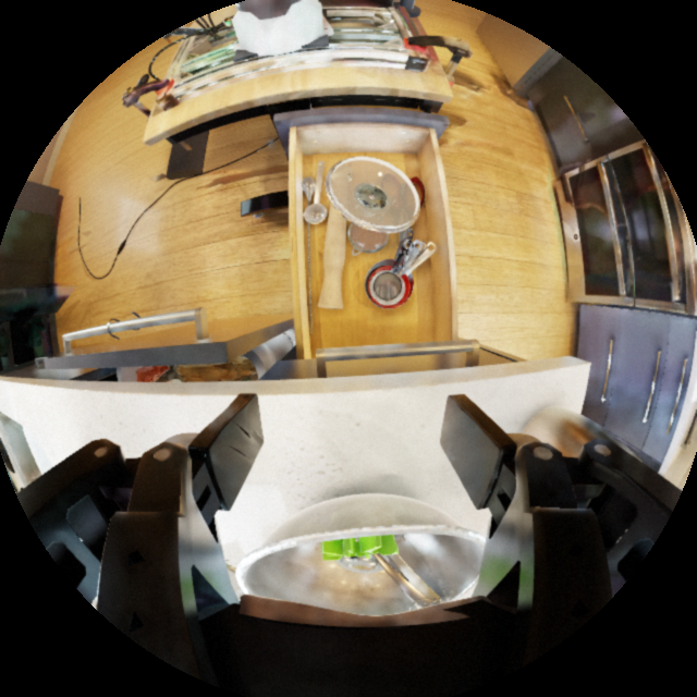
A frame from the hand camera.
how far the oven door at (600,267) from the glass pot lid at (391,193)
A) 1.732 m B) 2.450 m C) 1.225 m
C
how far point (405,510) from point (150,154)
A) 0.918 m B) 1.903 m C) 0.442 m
B
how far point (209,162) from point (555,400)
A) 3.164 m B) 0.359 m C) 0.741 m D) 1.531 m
D
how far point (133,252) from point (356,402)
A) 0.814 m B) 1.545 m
B
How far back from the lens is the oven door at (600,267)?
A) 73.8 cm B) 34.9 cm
A
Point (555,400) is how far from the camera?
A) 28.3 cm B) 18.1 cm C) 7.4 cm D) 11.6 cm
B
